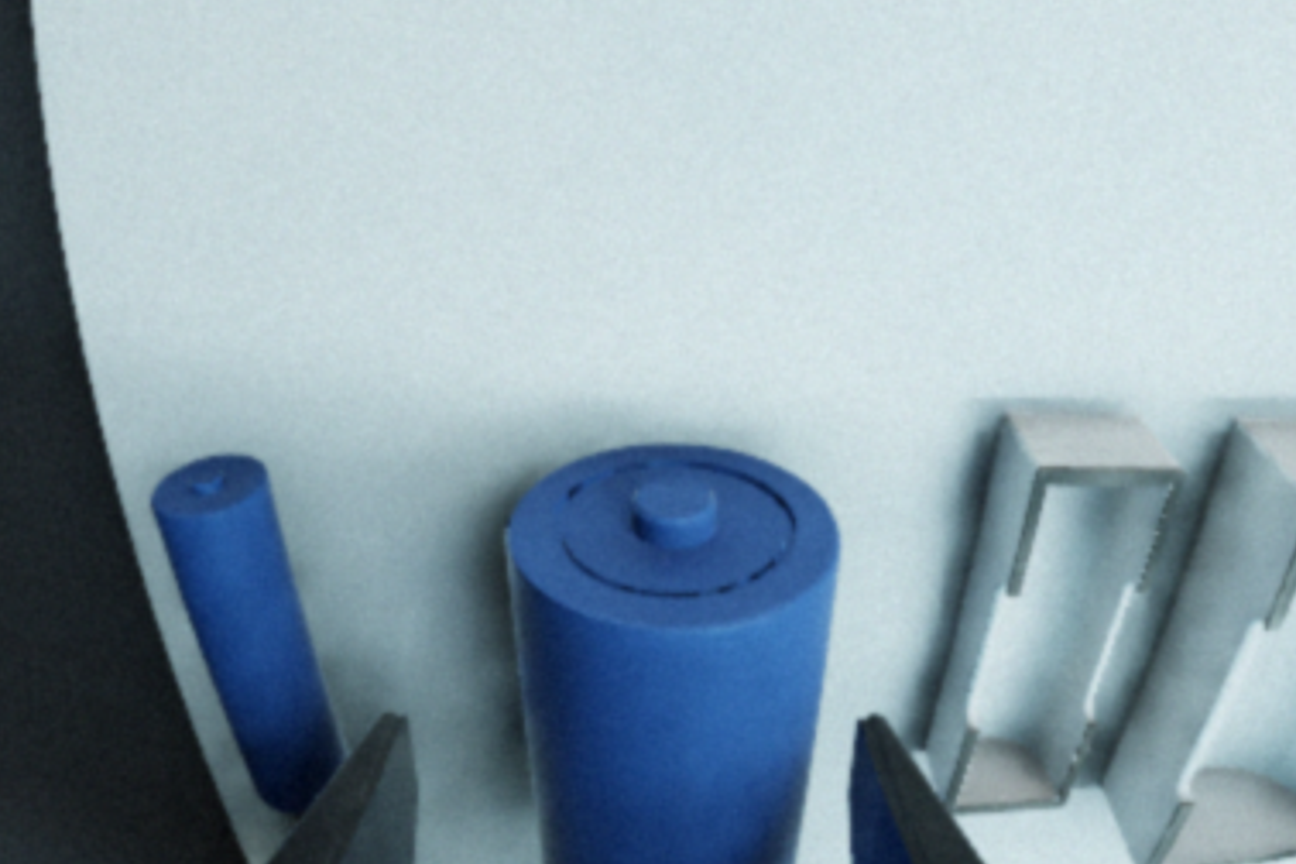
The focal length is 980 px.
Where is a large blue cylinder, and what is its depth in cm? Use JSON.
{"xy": [677, 684], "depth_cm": 8.3}
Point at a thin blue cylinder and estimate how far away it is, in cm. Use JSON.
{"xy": [234, 574], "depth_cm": 10.3}
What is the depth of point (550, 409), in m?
0.108
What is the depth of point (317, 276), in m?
0.101
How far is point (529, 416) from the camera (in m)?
0.108
